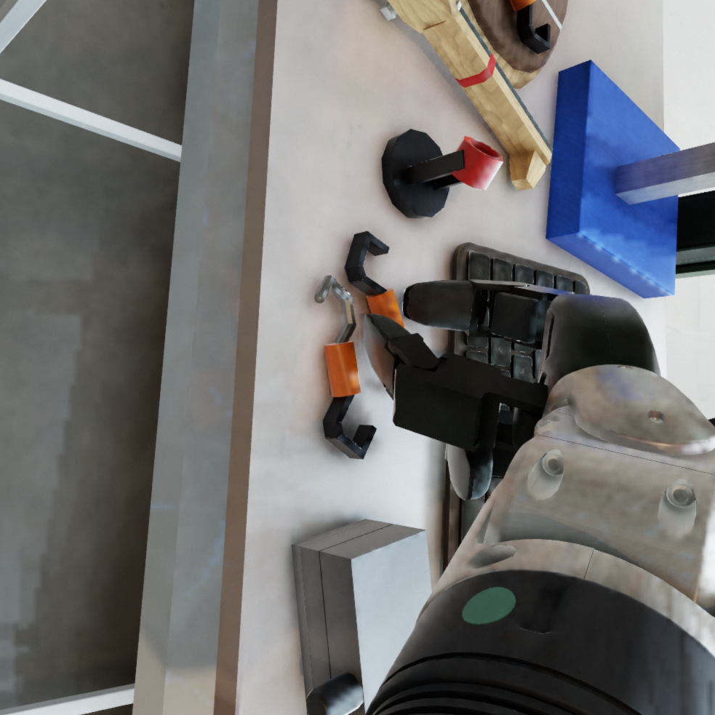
<question>I want the depth gap: how far behind the hook located at x=345, y=374 is point x=501, y=277? I need it in cm. A rough figure will do. Tell me briefly.</question>
<answer>Looks like 9 cm.</answer>
<question>how far apart the hook located at x=345, y=374 and the mic stand located at x=426, y=195
I need it in cm. A rough figure will do. Tell me briefly.</question>
<answer>Straight line: 11 cm.</answer>
<question>What's the as-the-crow-flies distance from point x=86, y=229 to point x=622, y=491? I need it in cm. A rough figure will do. Tell me briefly.</question>
<answer>That's roughly 98 cm.</answer>
<question>Need depth of point x=430, y=361 from the camera. I need it in cm. A rough figure will do. Tell me briefly.</question>
<answer>Close to 27 cm.</answer>
<question>How far from the camera would you say point x=78, y=161 is? I need it in cm. A rough figure will do. Tell me briefly.</question>
<answer>98 cm or so.</answer>
